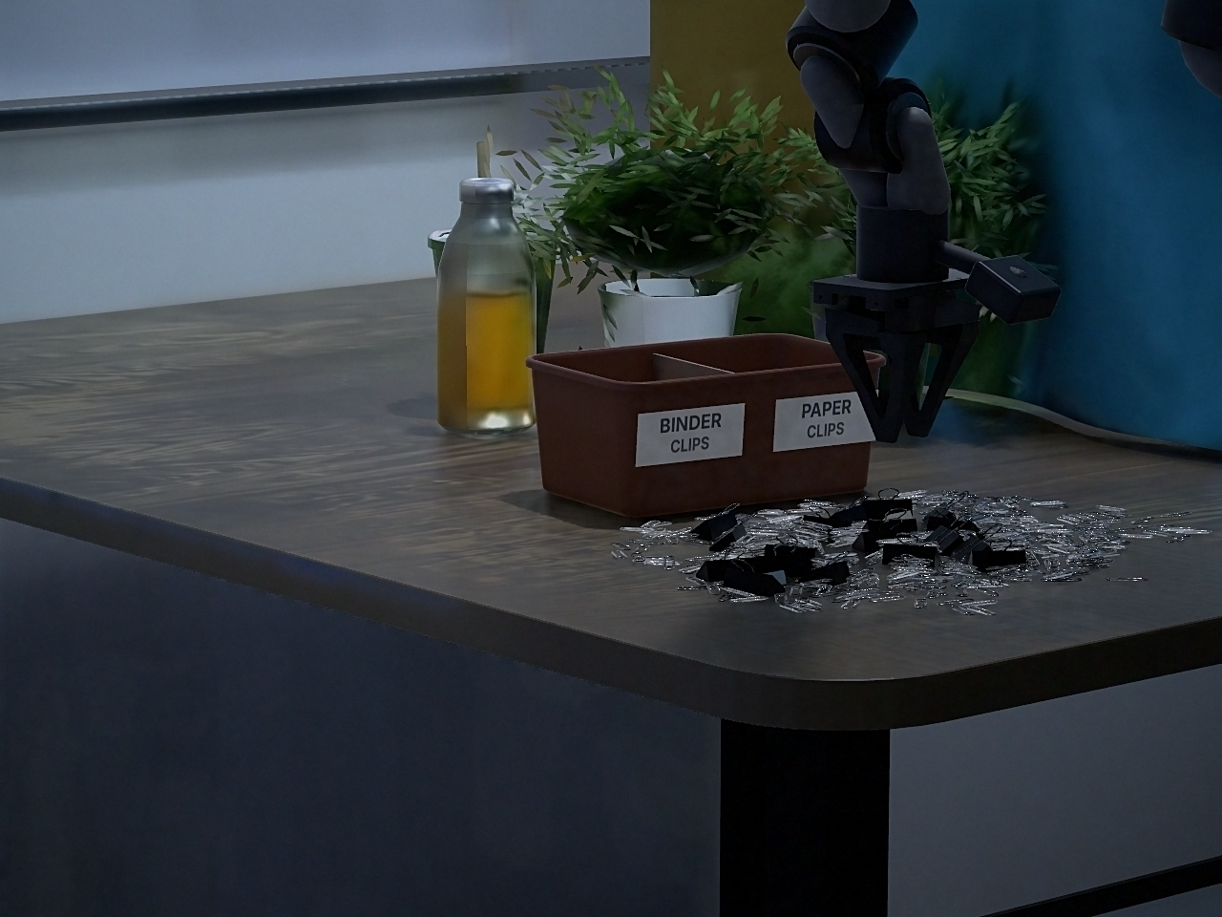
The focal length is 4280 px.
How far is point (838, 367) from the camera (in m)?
2.744
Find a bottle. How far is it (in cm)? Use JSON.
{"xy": [490, 360], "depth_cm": 297.9}
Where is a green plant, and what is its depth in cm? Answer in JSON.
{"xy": [670, 237], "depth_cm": 300.9}
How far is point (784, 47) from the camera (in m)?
3.123
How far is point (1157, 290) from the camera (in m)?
2.951
